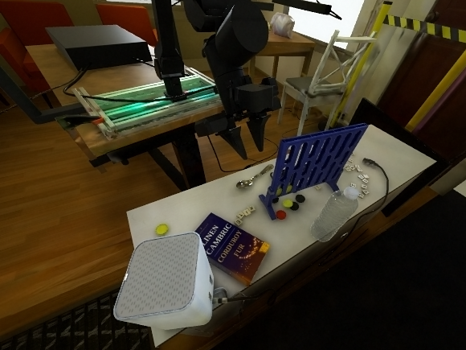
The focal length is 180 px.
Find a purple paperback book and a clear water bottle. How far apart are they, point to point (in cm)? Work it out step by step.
Purple paperback book: pixel (215, 240), depth ~ 45.6 cm
Clear water bottle: pixel (337, 204), depth ~ 39.0 cm
Difference across the image ~ 29.9 cm
Depth difference = 45.6 - 39.0 = 6.6 cm
Total distance = sqrt(difference across the image**2 + depth difference**2) = sqrt(29.9**2 + 6.6**2) = 30.6 cm
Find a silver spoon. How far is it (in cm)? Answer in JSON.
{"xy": [243, 183], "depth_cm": 62.2}
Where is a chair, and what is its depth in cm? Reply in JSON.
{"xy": [319, 89], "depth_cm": 164.8}
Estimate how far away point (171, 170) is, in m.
1.337
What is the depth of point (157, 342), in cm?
34.4
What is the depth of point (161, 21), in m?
0.467
